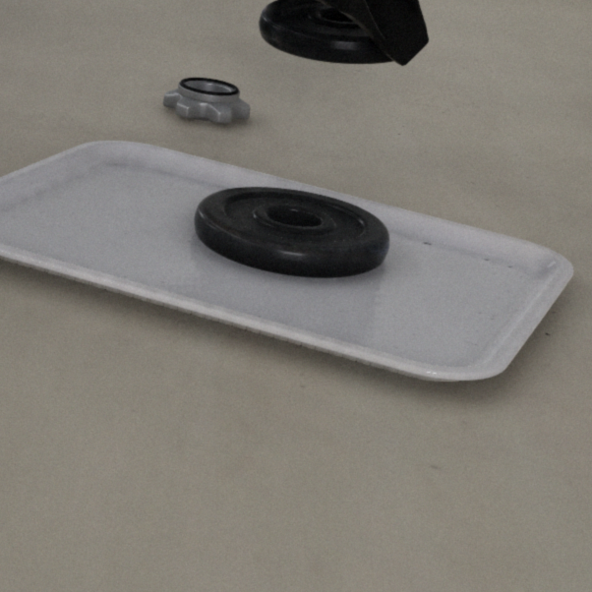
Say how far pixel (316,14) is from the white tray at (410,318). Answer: Looks like 25 cm.
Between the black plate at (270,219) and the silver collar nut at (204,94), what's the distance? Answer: 24 cm
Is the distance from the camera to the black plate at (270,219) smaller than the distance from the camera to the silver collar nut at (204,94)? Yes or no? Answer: yes
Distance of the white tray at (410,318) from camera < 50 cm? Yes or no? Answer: no
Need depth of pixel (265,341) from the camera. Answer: About 65 cm from the camera.
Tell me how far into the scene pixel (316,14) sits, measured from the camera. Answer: The camera is 87 cm from pixel (316,14).
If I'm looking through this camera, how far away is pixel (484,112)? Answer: About 109 cm.
